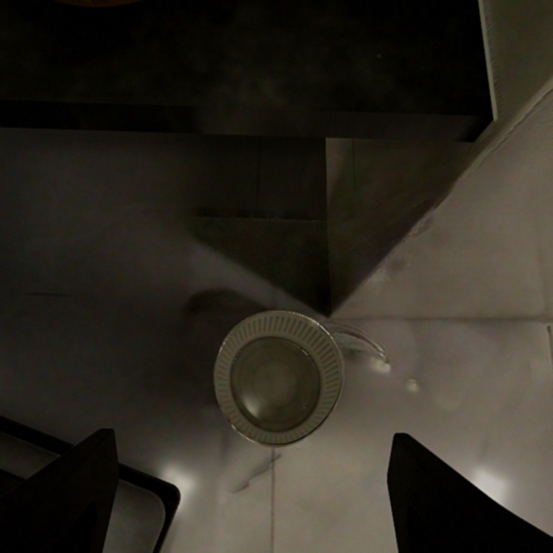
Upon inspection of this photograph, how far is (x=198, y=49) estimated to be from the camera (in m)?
0.336

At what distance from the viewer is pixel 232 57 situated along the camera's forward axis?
1.100ft

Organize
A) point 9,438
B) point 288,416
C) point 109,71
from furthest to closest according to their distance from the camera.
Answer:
point 288,416 → point 9,438 → point 109,71

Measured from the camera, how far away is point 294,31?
0.342 metres

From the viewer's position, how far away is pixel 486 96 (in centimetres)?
33.6

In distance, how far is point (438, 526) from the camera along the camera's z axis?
82 mm

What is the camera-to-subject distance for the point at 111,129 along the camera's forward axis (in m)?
0.355

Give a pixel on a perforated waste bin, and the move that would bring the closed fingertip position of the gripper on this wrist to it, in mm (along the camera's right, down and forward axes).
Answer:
[268,366], offset (-12, 148, 910)

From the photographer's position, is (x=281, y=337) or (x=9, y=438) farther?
(x=281, y=337)

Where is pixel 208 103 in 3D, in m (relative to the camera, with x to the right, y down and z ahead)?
(-0.045, -0.115, 0.326)

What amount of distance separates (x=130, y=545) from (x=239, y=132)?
681 mm

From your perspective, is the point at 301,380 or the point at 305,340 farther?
the point at 301,380

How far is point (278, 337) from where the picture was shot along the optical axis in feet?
3.408

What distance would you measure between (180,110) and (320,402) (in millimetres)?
748

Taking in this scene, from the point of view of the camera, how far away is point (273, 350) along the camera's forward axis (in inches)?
40.60

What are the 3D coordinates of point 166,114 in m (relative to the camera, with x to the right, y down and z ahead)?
(-0.075, -0.110, 0.335)

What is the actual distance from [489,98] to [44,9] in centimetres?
31.1

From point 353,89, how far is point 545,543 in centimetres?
31.3
